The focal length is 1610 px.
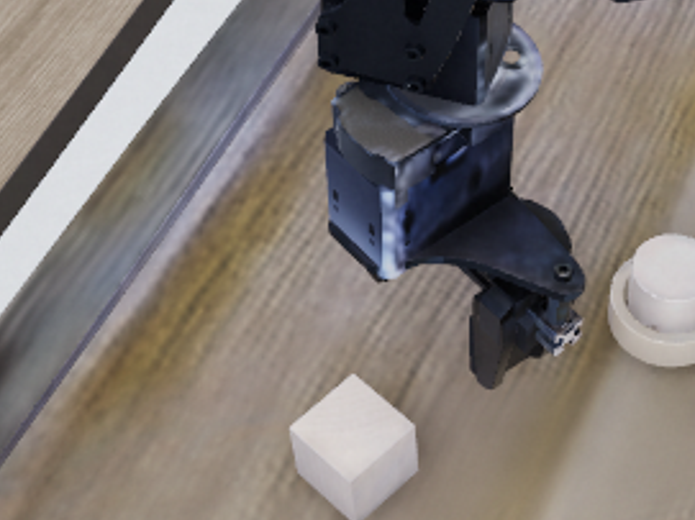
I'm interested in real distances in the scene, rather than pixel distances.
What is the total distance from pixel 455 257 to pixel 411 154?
4.3 centimetres

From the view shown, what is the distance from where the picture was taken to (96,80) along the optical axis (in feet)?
1.607

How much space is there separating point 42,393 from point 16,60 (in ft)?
0.447

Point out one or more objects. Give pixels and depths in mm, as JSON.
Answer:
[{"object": "short light wooden cylinder", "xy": [668, 265], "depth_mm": 553}, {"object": "light wooden cube", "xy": [362, 457], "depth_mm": 518}, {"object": "light wooden ring", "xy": [647, 344], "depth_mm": 557}]

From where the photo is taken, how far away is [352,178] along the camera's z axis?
426 millimetres

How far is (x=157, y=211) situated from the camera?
616 mm

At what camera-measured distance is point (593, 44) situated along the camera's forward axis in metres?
0.661

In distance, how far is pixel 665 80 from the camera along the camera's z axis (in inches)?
25.44

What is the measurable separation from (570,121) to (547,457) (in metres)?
0.153

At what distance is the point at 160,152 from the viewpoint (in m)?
0.634

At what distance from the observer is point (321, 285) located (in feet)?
1.959

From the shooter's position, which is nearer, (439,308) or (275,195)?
(439,308)

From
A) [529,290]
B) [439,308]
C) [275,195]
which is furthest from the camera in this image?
[275,195]

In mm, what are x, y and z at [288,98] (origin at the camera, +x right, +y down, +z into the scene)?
(-24, -66, 655)

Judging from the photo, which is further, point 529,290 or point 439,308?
point 439,308

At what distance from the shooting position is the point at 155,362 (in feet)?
1.909

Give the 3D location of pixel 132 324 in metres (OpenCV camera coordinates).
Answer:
(-0.079, 0.024, 0.593)

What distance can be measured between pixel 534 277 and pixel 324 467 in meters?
0.121
